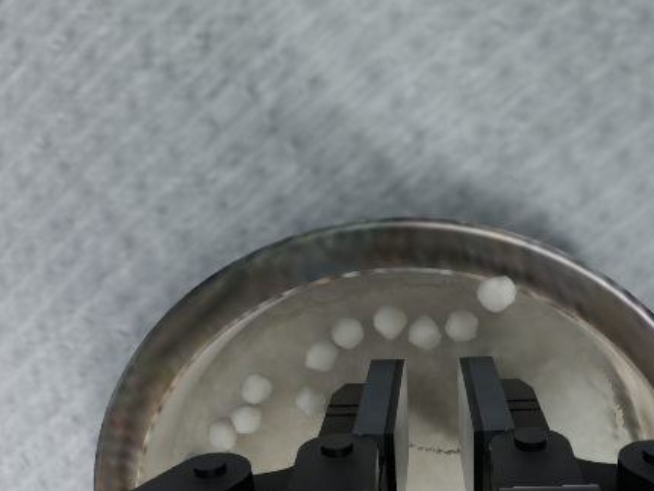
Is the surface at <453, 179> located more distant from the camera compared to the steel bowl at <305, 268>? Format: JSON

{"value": true}

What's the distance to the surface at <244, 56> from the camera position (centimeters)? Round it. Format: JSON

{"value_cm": 17}

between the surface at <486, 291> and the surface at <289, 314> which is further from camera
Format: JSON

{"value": "surface at <289, 314>"}

